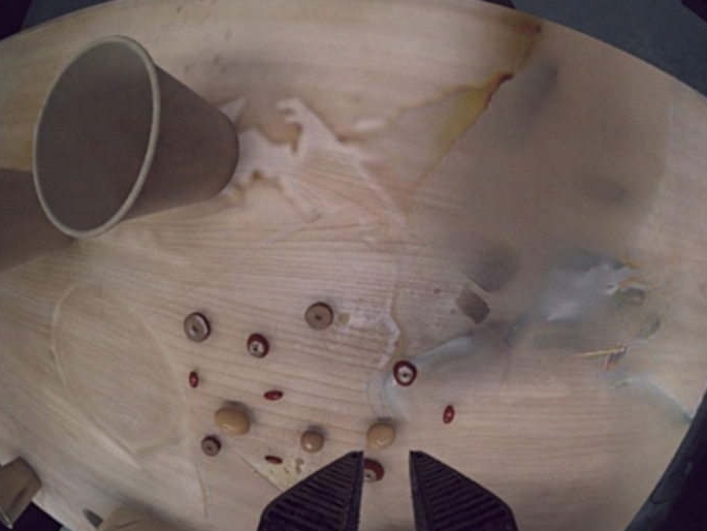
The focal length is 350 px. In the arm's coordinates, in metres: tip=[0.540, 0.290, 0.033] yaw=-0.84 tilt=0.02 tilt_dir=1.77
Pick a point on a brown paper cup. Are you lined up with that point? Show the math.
Brown paper cup: pixel (109, 110)
Going straight down, the gripper lands at: (387, 389)
Gap right in the image ≈ -0.126 m
Gap up in the image ≈ 0.148 m
Image right, in the arm's axes = (cos(yaw), sin(yaw)) = (cos(-0.84), sin(-0.84)) = (0.667, -0.745)
Image up, in the arm's axes = (-sin(yaw), cos(yaw)) = (0.745, 0.667)
Move = gap right × image right + gap up × image up = -0.126 × (0.667, -0.745) + 0.148 × (0.745, 0.667) = (0.026, 0.193) m
New position = tip + move = (0.540, 0.290) + (0.026, 0.193) = (0.566, 0.483) m
Distance to move = √(0.026² + 0.193²) = 0.195 m
Lined up (within 0.02 m)? 0.195 ≥ 0.02, so no
